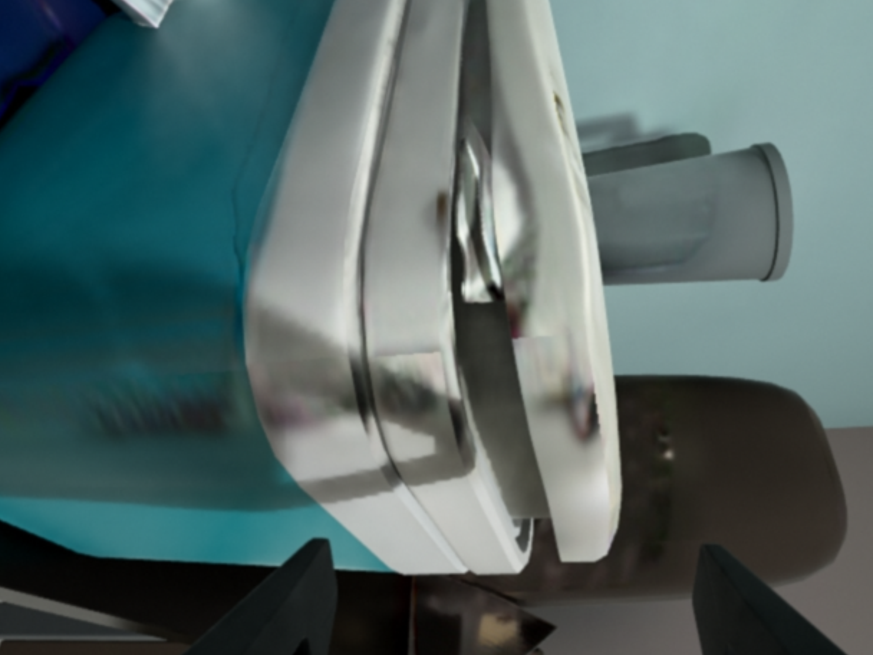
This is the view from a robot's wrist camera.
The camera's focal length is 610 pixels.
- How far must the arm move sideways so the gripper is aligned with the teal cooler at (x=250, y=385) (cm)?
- 6 cm left
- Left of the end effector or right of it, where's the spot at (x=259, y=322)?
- left
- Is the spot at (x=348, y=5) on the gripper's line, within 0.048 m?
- no
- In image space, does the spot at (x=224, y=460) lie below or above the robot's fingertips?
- above
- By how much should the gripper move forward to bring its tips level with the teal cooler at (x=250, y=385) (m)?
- 0.04 m
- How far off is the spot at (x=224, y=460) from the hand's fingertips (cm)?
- 8 cm
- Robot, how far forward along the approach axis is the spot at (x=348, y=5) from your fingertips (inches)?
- 6 in
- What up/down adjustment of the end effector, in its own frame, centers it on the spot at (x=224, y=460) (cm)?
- 1 cm down
